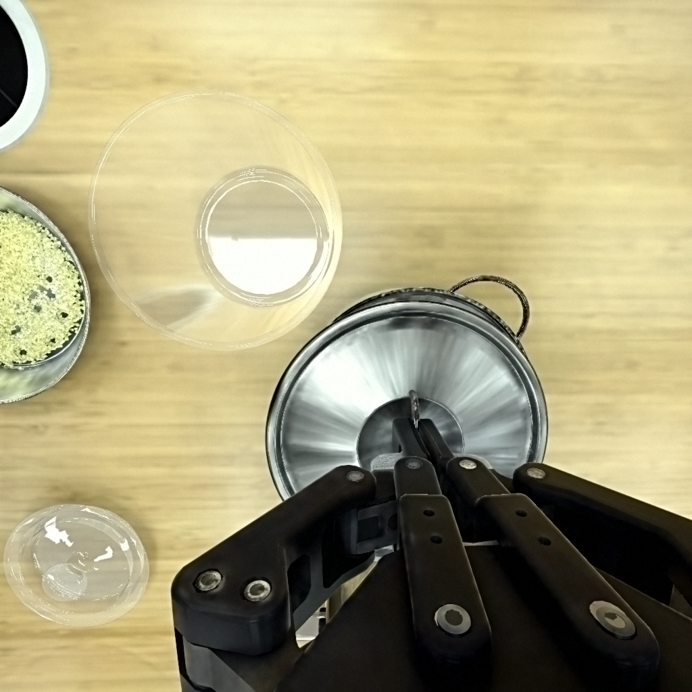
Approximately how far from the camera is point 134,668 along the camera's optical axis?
0.30 metres

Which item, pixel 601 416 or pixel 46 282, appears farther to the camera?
pixel 601 416

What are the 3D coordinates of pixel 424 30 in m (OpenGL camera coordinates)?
(0.042, 0.168, -0.218)

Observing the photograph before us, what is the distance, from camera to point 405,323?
0.17 meters

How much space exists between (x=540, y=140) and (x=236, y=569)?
257 millimetres

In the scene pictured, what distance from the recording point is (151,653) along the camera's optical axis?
0.30 m

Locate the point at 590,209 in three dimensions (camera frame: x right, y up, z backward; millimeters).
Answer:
(144, 80, -240)

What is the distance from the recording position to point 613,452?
27.4 centimetres

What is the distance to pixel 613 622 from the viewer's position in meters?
0.06

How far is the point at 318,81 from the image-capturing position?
0.726 ft

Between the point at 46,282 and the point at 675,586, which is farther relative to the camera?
the point at 46,282

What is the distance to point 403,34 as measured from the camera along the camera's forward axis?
218mm

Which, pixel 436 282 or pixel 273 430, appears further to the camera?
pixel 436 282

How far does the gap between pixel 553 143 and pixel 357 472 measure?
222mm

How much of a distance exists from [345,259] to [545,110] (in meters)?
0.14

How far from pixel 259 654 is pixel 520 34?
11.34 inches

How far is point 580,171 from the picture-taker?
0.23 meters
